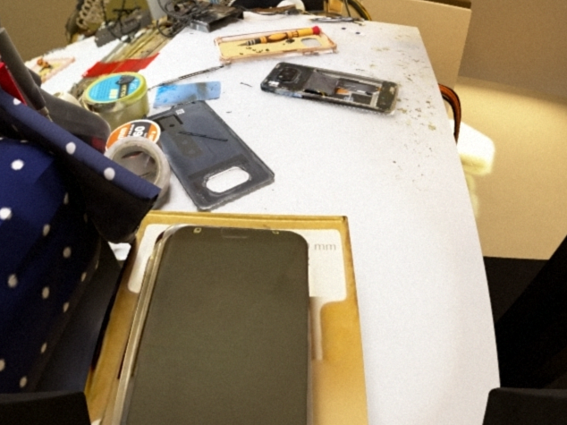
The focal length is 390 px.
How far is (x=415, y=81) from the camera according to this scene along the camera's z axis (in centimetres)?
47.9

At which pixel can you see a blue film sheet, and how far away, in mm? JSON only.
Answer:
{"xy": [181, 93], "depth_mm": 448}

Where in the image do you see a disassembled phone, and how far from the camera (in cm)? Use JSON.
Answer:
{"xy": [351, 93], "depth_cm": 44.6}

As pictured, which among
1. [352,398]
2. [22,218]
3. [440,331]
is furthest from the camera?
[440,331]

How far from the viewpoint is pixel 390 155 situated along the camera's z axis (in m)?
0.372

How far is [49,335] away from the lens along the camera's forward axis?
15.3cm

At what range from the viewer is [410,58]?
53.1 cm

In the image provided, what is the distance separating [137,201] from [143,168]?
20.7cm

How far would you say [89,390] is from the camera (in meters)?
0.158

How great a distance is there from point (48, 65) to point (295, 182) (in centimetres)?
33.2

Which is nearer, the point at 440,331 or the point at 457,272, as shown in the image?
the point at 440,331

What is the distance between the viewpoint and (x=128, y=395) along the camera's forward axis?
0.141 meters

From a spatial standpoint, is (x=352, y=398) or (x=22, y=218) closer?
(x=22, y=218)

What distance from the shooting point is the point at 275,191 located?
1.103 feet

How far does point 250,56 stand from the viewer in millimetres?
504

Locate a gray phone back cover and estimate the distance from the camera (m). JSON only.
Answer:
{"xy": [190, 171], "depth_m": 0.351}

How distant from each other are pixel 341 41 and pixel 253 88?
20.5 centimetres

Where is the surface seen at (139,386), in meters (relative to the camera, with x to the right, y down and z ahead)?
(-0.058, 0.072, 0.140)

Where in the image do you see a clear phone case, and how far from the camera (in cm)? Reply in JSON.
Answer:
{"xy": [226, 56], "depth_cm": 49.7}

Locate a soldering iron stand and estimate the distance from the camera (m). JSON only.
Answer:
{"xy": [200, 22], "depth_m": 0.584}

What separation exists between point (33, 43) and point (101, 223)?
33.6cm

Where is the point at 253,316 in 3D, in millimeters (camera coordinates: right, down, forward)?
(-13, 46, 165)
